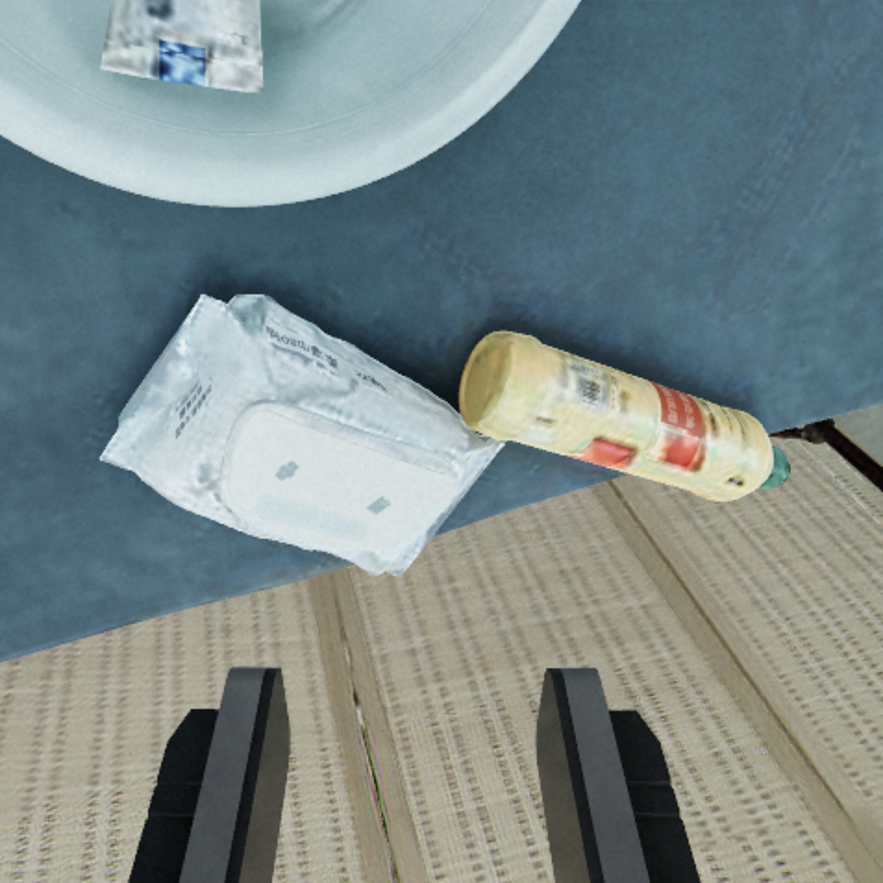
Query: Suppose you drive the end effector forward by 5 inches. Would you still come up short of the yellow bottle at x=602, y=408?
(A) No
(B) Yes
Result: (B) Yes
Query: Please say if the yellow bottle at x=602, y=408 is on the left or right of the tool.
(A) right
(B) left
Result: (A) right
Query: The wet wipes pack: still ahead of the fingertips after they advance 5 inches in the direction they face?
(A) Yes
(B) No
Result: (A) Yes
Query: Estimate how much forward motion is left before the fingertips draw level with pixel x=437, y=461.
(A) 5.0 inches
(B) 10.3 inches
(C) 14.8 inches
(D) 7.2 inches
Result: (B) 10.3 inches
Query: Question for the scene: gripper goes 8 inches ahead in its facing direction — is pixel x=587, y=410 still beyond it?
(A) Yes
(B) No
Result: (A) Yes
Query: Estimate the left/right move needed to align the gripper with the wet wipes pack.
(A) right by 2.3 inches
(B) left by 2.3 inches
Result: (B) left by 2.3 inches
